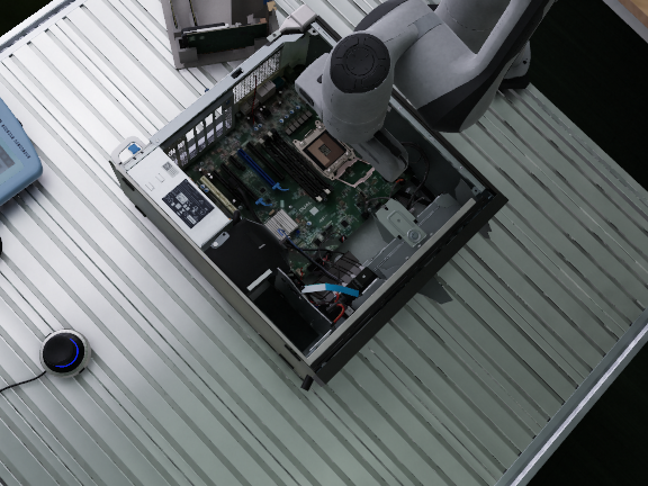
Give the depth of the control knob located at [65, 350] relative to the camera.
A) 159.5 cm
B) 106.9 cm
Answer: B
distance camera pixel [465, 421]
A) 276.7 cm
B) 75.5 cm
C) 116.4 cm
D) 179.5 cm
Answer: C
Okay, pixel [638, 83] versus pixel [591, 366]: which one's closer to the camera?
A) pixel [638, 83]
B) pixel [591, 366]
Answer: B
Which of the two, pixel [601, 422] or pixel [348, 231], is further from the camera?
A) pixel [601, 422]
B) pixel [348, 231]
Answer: A
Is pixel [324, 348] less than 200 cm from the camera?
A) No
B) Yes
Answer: B
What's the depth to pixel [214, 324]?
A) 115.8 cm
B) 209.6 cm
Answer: A
